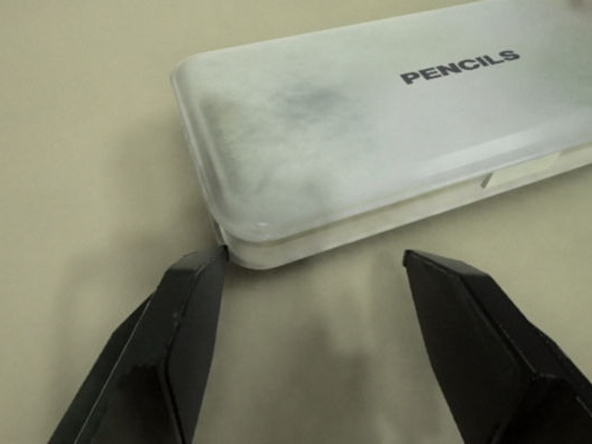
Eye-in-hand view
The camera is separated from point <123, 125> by one hundred fifty-one millimetres.
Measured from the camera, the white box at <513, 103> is one hundred nineteen millimetres away.
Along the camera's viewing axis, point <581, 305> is one hundred twenty-one millimetres out.
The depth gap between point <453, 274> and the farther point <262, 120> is twenty-nine millimetres.
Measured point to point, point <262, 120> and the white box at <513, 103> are eighty-six millimetres apart.
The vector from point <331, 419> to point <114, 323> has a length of seventy-four millimetres.
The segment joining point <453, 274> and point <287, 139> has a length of fifty-nine millimetres.
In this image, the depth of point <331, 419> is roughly ninety-eight millimetres.
